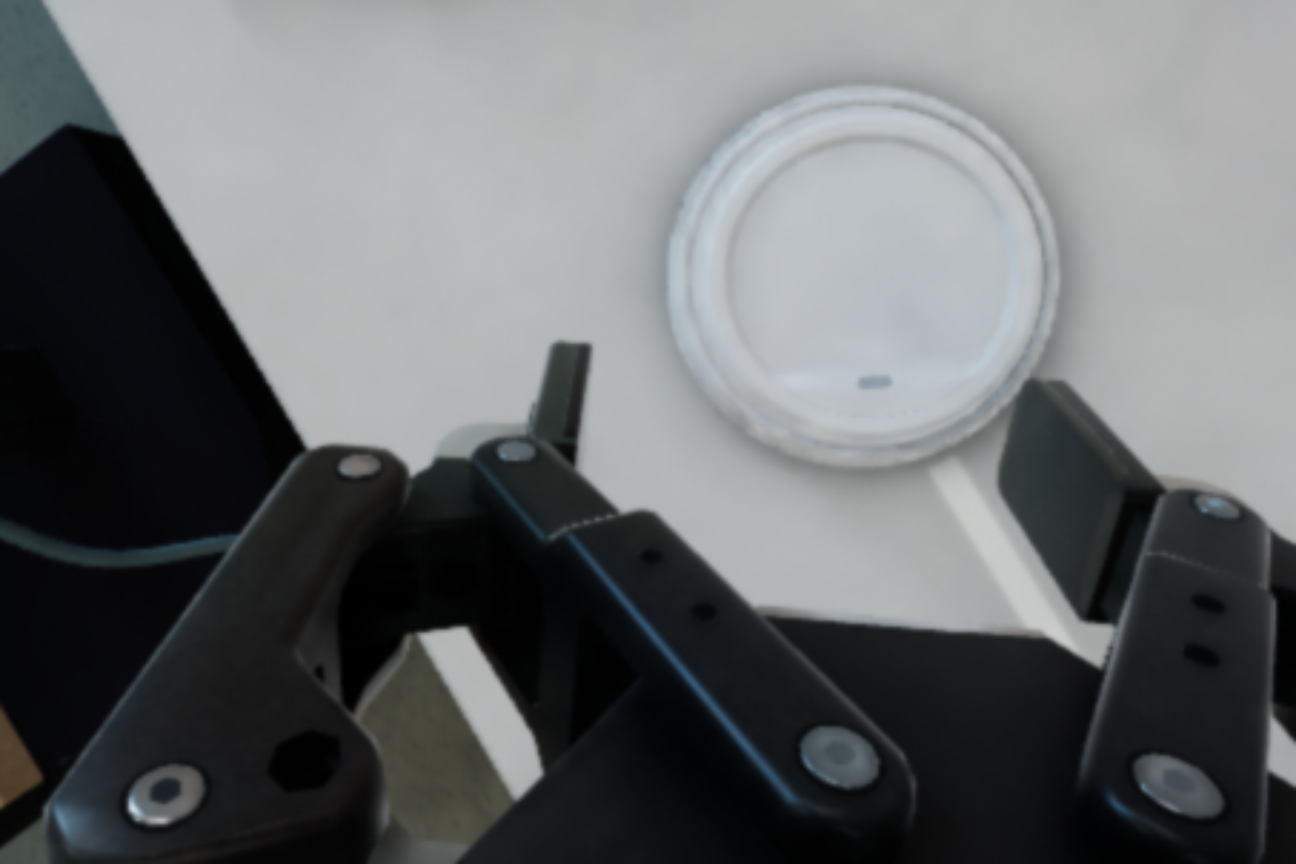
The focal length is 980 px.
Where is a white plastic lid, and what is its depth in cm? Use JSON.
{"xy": [865, 267], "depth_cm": 22.3}
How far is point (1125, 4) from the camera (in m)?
0.229
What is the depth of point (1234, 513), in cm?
11.8
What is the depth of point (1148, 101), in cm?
22.9
